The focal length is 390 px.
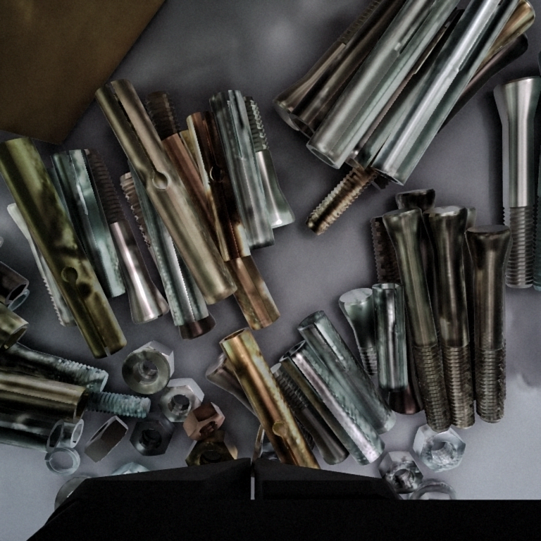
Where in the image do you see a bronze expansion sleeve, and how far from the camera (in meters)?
(179, 212), 0.100 meters

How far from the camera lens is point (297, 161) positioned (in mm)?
120

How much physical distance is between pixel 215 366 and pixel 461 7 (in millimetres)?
128

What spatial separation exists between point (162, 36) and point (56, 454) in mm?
141

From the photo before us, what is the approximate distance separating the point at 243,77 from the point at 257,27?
0.046 ft

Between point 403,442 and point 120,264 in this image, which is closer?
point 120,264

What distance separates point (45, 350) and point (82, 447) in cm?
3.7

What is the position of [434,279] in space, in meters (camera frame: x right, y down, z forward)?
(0.050, 0.003, 0.119)

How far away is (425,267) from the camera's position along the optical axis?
117 mm

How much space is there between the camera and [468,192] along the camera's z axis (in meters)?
0.122

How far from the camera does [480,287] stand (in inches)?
4.37

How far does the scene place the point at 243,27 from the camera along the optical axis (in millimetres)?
113

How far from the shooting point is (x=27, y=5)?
74 millimetres

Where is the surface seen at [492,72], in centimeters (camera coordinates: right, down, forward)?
(6.1, -5.4, 10.8)

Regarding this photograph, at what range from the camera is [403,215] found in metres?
0.105

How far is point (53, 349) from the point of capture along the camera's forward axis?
0.430 feet

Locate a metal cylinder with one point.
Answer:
(368, 404)

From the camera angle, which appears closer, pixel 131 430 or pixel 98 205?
pixel 98 205
